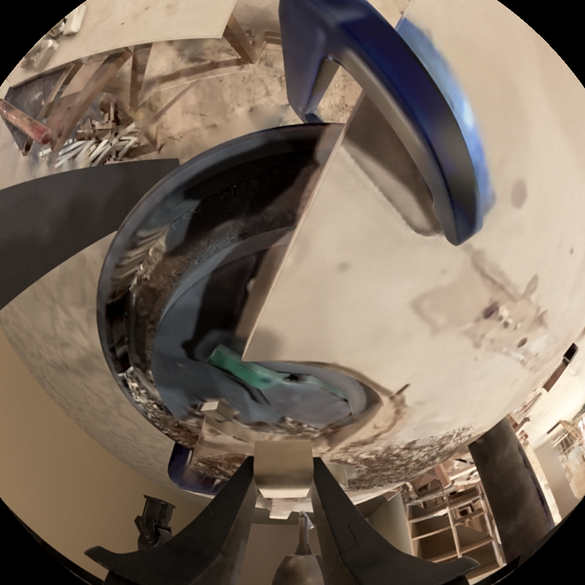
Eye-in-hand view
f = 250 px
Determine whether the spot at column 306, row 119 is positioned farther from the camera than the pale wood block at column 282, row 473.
yes

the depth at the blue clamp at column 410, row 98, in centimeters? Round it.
4 cm

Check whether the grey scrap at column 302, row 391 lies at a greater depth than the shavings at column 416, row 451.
no

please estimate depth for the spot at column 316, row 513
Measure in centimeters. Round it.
7 cm

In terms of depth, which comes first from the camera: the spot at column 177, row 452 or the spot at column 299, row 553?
the spot at column 299, row 553

